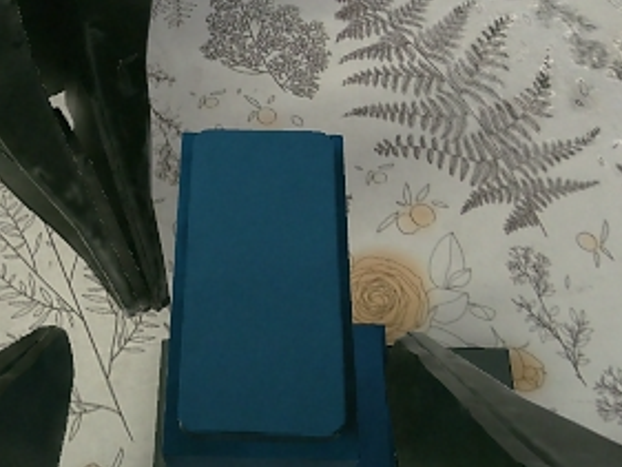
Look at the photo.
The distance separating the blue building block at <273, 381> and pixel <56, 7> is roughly 13.4 cm.
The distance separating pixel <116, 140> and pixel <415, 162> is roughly 16.9 cm.
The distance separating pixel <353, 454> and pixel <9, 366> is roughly 5.6 cm.
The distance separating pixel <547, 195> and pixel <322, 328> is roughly 24.3 cm.
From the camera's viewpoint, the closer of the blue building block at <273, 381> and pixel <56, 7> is the blue building block at <273, 381>.
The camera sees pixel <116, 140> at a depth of 22.3 cm.
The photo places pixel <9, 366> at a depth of 11.3 cm.
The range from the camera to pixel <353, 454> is 13.3 cm.
